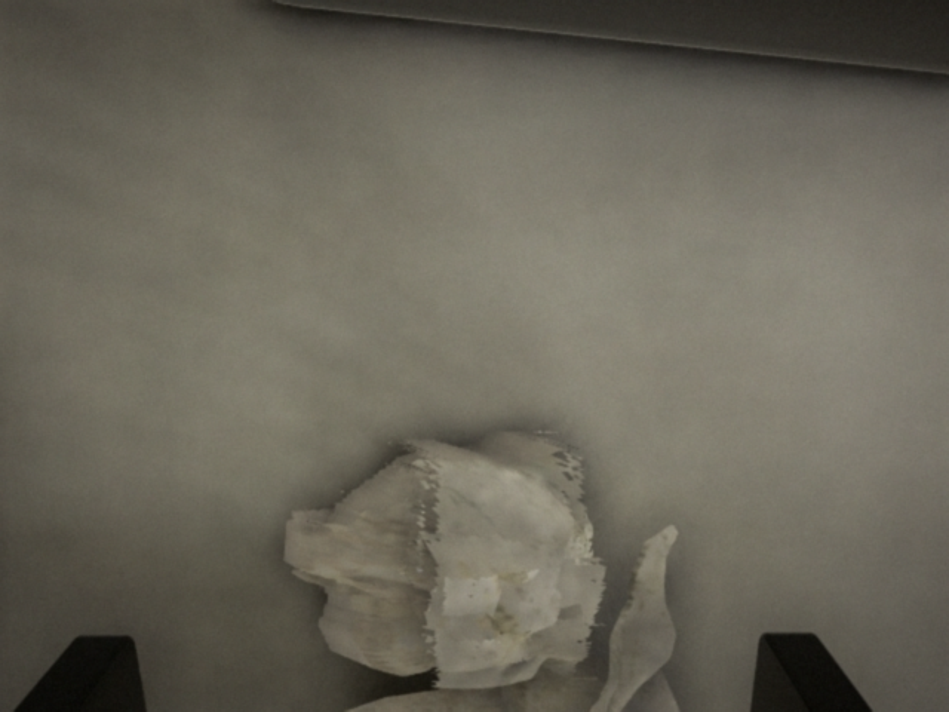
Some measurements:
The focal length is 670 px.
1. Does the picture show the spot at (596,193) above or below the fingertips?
above
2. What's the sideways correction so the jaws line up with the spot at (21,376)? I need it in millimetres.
78mm to the left
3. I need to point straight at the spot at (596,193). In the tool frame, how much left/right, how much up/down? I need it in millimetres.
25mm to the right / 66mm up
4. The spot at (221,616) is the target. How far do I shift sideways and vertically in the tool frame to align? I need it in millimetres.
45mm to the left / 12mm down
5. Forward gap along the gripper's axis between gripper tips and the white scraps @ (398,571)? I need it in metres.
0.007m
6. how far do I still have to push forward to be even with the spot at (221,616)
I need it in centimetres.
1.9cm
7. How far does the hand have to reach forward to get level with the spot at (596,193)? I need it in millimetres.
28mm
